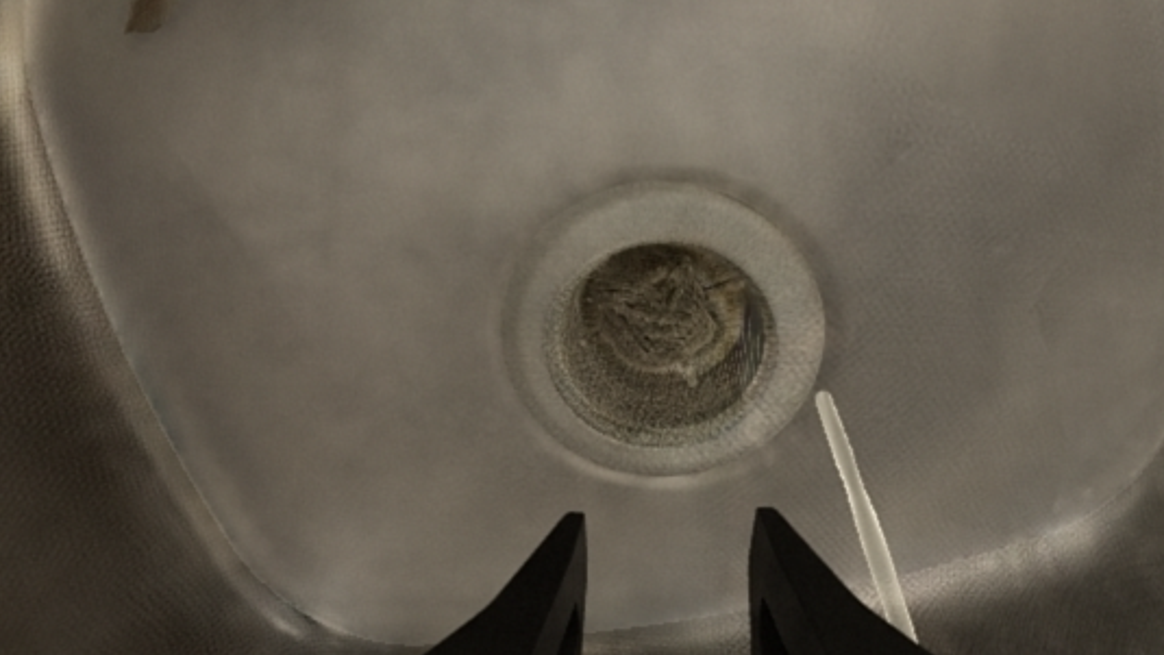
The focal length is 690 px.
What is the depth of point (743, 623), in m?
0.230
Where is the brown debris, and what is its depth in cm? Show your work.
Location: (638, 301)
Endpoints: (598, 326), (700, 288)
Size in the image = √((700 - 598)² + (326 - 288)²) = 109 px
Real size ≈ 3.4 cm
Distance from the camera = focal length × real size / size in the image = 690 × 3.4 / 109 = 21.5 cm
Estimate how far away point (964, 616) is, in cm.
21.6
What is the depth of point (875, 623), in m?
0.068
